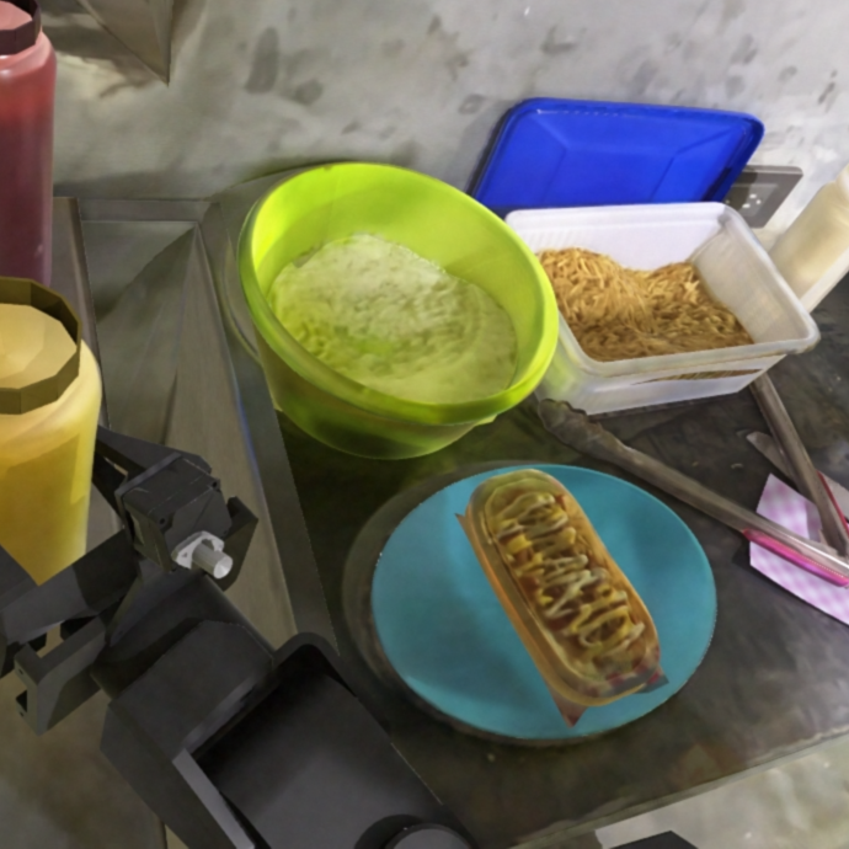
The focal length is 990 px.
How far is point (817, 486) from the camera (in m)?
0.856
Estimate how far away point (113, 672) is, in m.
0.363
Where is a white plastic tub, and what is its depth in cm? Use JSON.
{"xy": [732, 266], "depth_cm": 93.3}
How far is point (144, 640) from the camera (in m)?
0.361
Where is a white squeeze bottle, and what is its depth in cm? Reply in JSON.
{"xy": [828, 227], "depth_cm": 84.9}
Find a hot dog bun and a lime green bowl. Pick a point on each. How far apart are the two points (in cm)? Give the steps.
Hot dog bun: at (527, 555), depth ≈ 67.8 cm
Lime green bowl: at (404, 206), depth ≈ 82.0 cm
Gap across the image ≈ 27.8 cm
Depth gap = 82.0 - 67.8 = 14.2 cm
Distance = √(gap across the image² + depth gap²) = √(27.8² + 14.2²) = 31.2 cm
